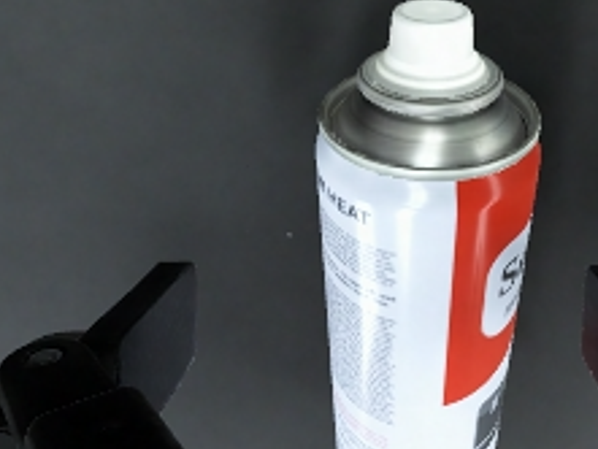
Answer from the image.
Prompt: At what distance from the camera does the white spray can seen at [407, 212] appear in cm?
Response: 11.9

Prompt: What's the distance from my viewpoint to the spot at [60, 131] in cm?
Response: 17.2

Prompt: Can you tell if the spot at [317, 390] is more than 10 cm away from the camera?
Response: yes

